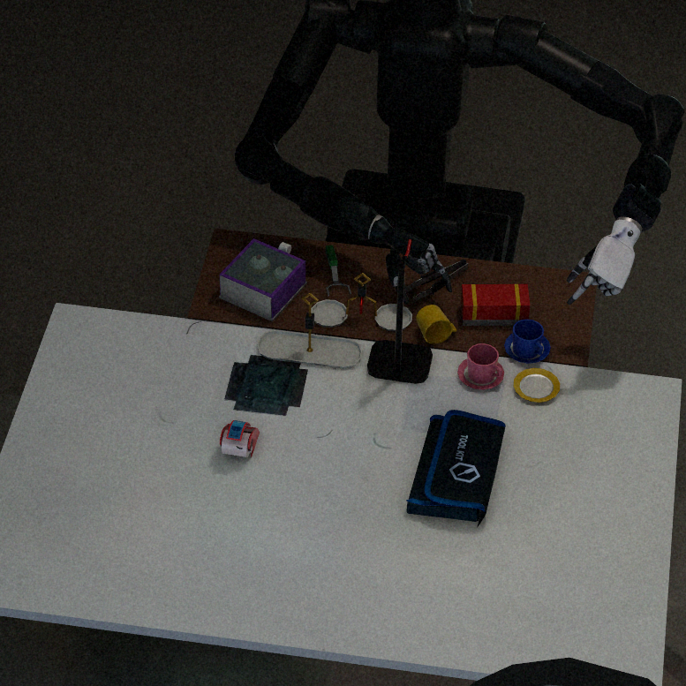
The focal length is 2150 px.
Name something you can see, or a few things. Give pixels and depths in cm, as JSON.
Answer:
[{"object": "black case", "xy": [467, 490], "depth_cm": 401.5}, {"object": "red striped box", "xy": [473, 300], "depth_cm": 435.6}, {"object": "cake box", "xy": [262, 268], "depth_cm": 440.2}, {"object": "black stand", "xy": [391, 358], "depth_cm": 430.6}, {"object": "plate", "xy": [328, 312], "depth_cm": 440.8}, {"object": "long platter", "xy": [303, 350], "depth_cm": 432.8}]

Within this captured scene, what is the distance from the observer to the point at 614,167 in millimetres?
5885

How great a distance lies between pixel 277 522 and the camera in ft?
13.180

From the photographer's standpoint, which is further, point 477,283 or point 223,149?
point 223,149

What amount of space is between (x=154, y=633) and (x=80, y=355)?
0.705 m

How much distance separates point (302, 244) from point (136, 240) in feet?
3.902

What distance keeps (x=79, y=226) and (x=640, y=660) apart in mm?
2411

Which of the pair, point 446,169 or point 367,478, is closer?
point 367,478

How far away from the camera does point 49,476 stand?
13.420ft

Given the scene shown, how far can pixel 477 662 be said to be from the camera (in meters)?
3.796

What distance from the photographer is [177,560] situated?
3.951 meters

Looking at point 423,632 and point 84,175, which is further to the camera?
point 84,175

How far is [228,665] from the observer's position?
4.695 m

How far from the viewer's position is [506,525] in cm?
401.8

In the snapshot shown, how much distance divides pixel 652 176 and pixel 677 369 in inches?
47.87

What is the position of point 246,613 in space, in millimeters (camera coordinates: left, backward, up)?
(173, -3867, -485)

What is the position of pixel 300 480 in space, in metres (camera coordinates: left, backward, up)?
(0.081, -4.090, -0.262)

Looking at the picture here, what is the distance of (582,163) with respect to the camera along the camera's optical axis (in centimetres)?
589.4
